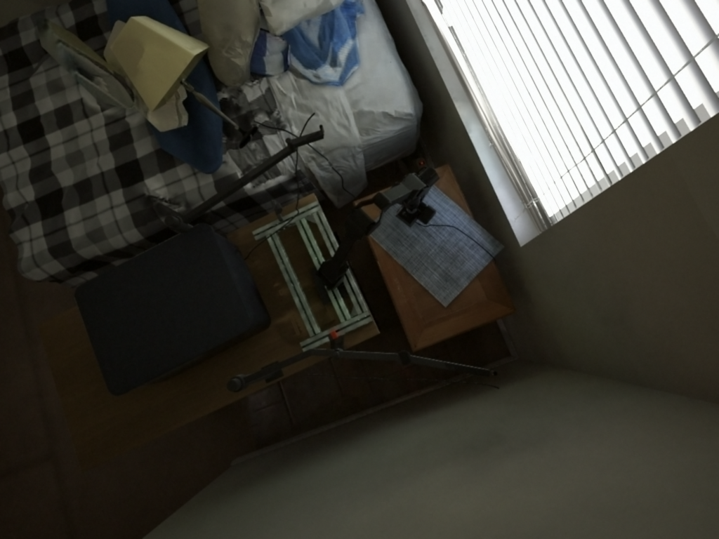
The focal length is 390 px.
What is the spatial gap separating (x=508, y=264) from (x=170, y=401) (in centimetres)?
142.4

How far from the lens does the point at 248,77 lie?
66.18 inches

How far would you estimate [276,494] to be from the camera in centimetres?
125.4

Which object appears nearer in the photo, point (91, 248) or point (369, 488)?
point (369, 488)

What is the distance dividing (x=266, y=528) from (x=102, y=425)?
0.873 metres

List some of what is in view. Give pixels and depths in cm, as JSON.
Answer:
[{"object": "window blinds", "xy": [541, 215], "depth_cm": 128.7}]

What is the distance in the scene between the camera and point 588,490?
0.636m

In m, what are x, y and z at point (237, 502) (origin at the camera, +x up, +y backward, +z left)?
(-0.785, -1.332, 0.411)

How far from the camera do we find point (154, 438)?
4.771ft

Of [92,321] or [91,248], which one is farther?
[91,248]

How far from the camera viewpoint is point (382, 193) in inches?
44.78

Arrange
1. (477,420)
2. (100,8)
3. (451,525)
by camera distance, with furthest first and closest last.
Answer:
(100,8), (477,420), (451,525)

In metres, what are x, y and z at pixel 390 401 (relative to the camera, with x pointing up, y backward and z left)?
(-0.696, -2.076, -0.161)

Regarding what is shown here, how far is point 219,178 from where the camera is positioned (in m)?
1.653

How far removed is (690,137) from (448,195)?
1009 millimetres

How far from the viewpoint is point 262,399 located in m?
2.175

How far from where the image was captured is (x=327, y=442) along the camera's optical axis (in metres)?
1.731

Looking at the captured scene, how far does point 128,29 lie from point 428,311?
1.430m
